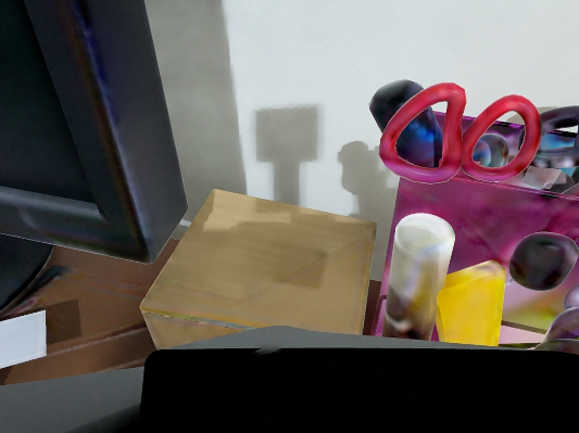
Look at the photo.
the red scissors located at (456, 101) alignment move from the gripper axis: 5 centimetres right, 5 centimetres up.
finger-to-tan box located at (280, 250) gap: 13 centimetres.
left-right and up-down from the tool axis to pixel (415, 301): 4 centimetres right, 2 centimetres down.
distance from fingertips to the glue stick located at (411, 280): 9 centimetres.
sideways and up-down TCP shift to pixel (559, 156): 10 centimetres right, 3 centimetres up.
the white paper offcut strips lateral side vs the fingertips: Left.
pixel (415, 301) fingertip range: 10 centimetres.
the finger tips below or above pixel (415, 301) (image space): Below.
